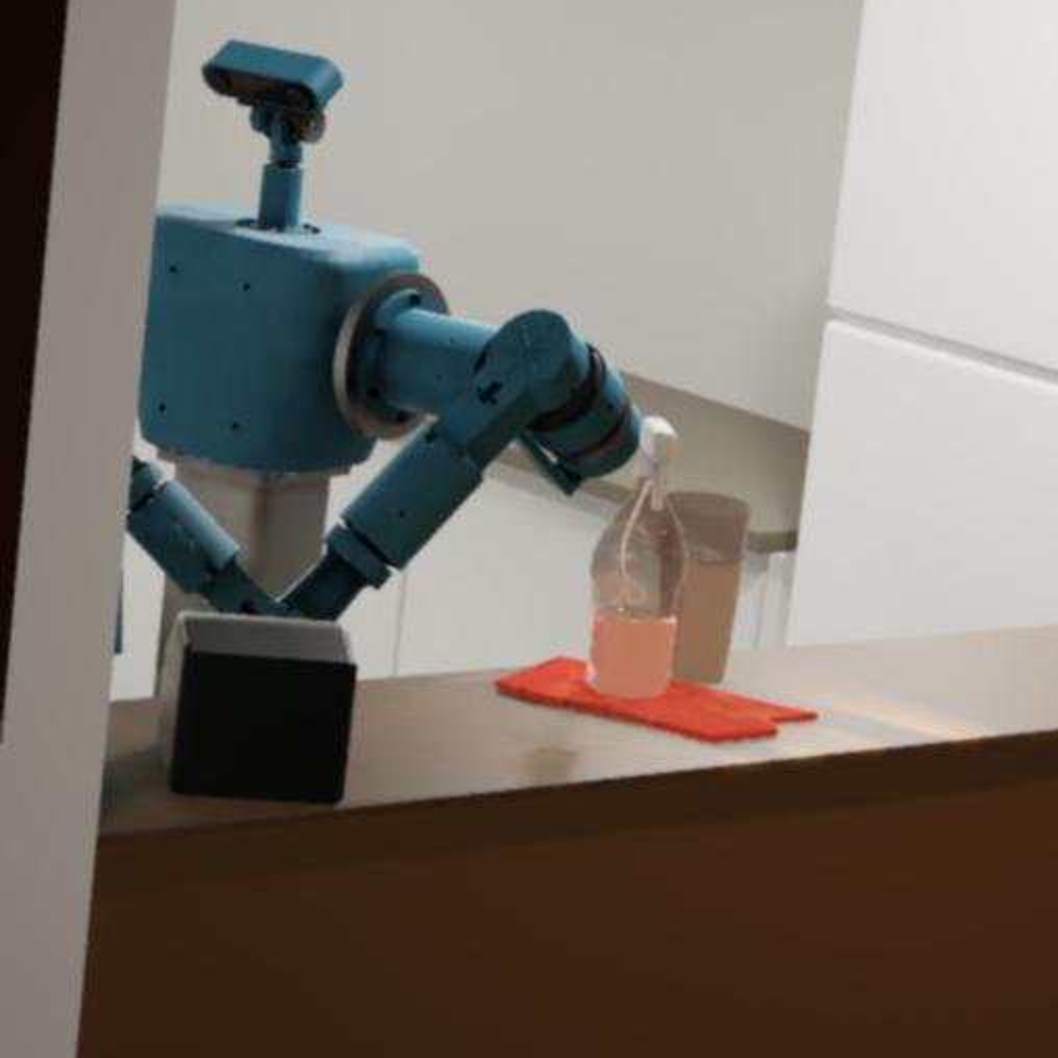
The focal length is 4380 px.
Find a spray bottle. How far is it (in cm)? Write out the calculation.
Position in the image: (625, 582)
Edges: (593, 580), (677, 593)
Size in the image = sqrt((677 - 593)**2 + (593 - 580)**2) = 85 px
Actual size ~ 7.5 cm
Depth = focal length * actual size / size in the image = 4380 * 7.5 / 85 = 386.5 cm
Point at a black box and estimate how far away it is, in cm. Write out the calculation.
Position in the image: (244, 707)
Edges: (249, 799), (263, 616)
Size in the image = sqrt((263 - 249)**2 + (799 - 616)**2) = 184 px
Actual size ~ 15.0 cm
Depth = focal length * actual size / size in the image = 4380 * 15.0 / 184 = 357.1 cm
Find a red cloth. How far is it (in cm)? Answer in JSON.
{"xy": [536, 682], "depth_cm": 384.7}
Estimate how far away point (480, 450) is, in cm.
427.9
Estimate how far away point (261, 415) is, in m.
4.470
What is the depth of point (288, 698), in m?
3.397
